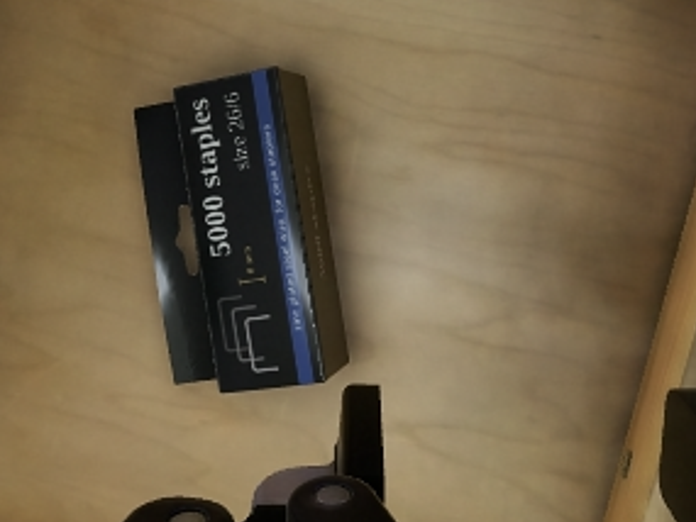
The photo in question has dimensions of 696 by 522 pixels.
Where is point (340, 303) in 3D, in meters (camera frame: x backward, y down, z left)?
(-0.325, 0.016, 0.003)

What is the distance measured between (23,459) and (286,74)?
200mm

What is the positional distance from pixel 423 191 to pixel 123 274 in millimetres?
127

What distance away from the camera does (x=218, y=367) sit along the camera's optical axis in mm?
309

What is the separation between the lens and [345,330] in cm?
32.7

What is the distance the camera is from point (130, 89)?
0.342 metres

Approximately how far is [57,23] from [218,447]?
0.181 meters

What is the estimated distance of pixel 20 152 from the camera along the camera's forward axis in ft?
1.177

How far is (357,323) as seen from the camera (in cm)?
32.6

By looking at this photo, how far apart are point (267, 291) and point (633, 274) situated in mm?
126

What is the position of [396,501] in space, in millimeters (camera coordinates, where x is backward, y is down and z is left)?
(-329, 89, -19)

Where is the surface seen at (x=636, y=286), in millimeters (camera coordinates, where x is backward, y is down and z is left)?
(-295, 9, -100)

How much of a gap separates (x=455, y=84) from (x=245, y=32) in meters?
0.083

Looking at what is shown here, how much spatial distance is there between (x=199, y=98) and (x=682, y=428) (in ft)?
0.668

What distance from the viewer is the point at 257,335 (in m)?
0.303

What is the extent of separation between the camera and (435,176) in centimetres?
31.1

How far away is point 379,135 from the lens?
315 mm

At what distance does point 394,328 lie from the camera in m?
0.322
